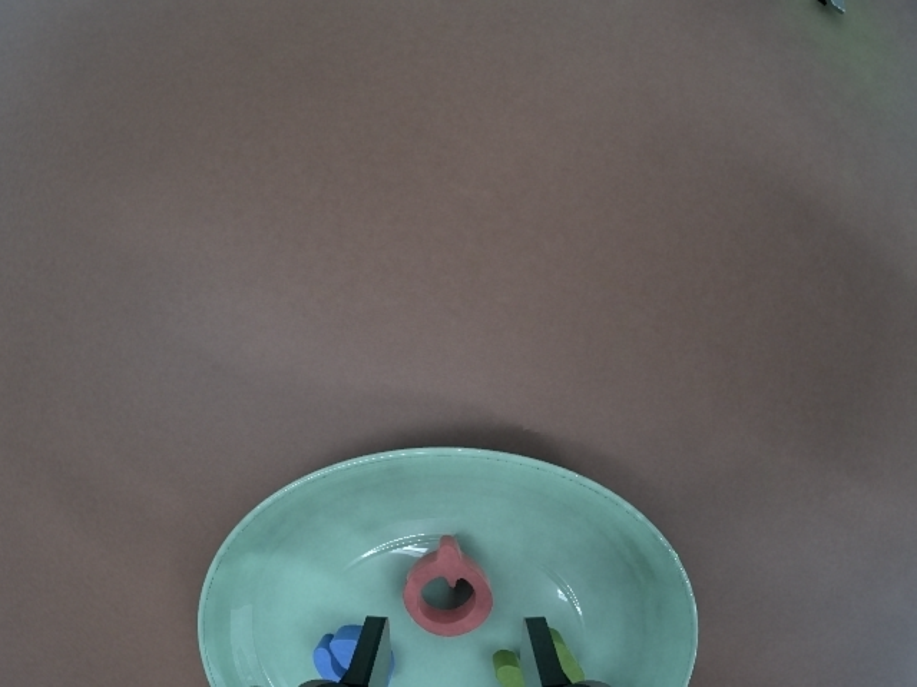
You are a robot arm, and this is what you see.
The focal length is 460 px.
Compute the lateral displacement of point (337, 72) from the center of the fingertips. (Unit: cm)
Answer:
5.2 cm to the left.
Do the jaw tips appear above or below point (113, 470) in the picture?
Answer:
Below.
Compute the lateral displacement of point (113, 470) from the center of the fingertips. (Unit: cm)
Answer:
16.0 cm to the left.
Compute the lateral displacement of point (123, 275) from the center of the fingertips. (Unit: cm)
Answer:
15.2 cm to the left.
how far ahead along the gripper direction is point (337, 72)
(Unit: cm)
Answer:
3.9 cm.
